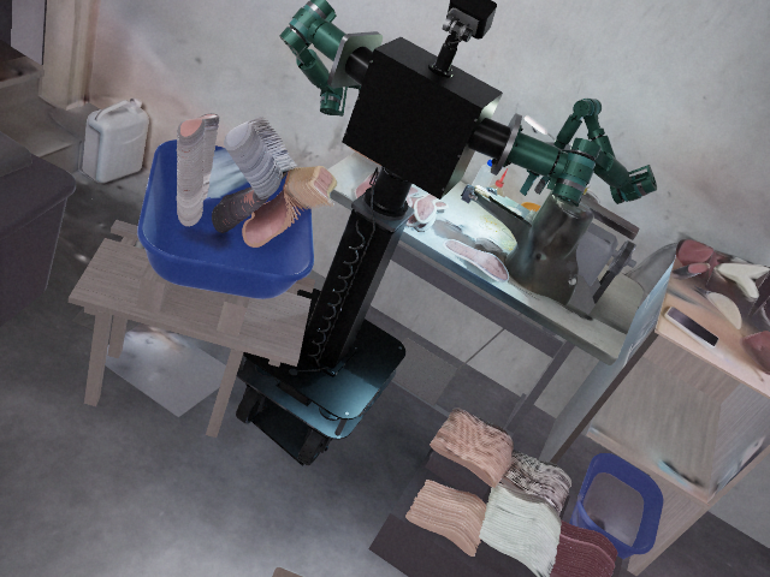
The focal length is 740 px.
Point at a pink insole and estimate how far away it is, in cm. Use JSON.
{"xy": [265, 225], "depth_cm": 245.8}
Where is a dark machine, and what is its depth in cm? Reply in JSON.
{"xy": [562, 245], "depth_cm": 239.2}
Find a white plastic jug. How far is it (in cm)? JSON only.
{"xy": [111, 161], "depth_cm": 336.8}
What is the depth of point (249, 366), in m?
2.534
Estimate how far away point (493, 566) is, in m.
2.297
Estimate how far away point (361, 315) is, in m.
2.411
